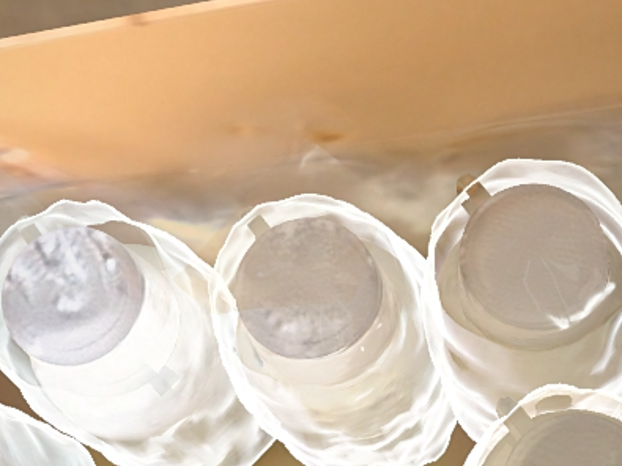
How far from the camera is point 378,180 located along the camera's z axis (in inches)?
35.17

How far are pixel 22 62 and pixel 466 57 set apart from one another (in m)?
0.216

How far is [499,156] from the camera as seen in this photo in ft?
2.868

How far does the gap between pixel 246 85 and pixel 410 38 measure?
88mm

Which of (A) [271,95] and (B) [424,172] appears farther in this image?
(B) [424,172]

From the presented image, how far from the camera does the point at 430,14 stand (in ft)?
2.206

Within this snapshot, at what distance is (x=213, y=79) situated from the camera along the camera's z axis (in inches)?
28.19

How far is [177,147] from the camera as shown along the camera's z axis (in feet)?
2.638

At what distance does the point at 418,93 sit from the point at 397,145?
8.1 cm

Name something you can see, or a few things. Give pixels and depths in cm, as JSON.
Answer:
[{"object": "wrapped cylindrical container", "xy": [320, 378], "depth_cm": 79.1}]

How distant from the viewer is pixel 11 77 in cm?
68.3

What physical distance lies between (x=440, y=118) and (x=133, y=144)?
0.553ft

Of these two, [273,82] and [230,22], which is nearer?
[230,22]

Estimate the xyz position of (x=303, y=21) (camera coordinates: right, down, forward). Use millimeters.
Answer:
(-3, -96, 662)

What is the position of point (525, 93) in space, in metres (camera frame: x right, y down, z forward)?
(0.115, -0.075, 0.780)

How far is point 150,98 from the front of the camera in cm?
73.0

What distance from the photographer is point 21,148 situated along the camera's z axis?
0.780 m

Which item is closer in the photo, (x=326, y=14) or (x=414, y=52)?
(x=326, y=14)
